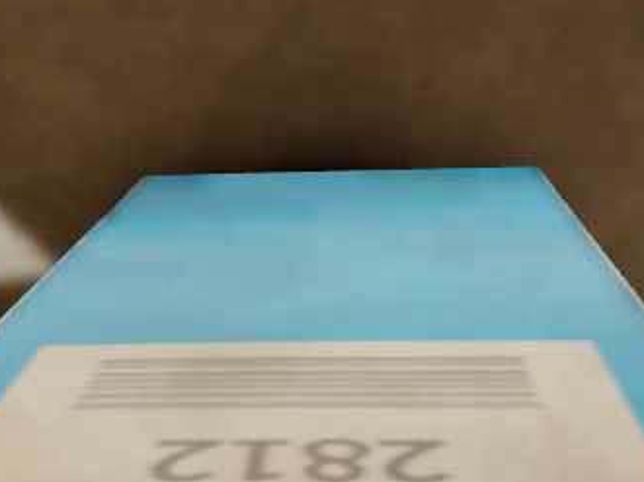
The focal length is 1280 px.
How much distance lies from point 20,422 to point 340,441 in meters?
0.025

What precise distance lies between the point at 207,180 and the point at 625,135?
7.0cm

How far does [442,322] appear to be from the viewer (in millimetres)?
115

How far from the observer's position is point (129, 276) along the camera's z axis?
137mm

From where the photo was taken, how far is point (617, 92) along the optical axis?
0.678ft

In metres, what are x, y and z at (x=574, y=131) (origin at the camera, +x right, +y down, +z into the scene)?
(0.042, -0.018, 0.209)

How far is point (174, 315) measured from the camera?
0.398 ft

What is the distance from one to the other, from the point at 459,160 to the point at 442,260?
0.075 metres

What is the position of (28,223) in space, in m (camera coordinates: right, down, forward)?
(-0.048, -0.003, 0.213)

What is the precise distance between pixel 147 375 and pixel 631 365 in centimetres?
3.9

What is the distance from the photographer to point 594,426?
89 millimetres

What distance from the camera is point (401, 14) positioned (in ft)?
0.669

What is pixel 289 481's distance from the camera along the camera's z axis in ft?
0.271

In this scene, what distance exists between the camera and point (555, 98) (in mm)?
207

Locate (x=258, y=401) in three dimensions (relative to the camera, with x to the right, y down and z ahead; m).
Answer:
(-0.005, 0.012, 0.097)

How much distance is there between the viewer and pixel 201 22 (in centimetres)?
20.4

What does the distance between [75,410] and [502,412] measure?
0.032 metres

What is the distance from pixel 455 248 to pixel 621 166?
7.7cm
